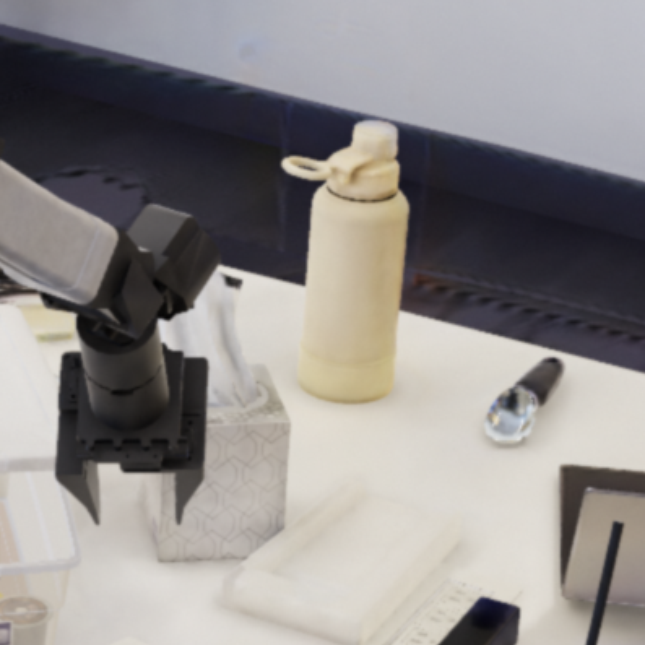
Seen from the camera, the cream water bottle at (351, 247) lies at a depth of two hundred fifty-one centimetres.
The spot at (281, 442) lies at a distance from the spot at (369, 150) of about thirty-seven centimetres.
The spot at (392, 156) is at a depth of two hundred fifty-two centimetres.
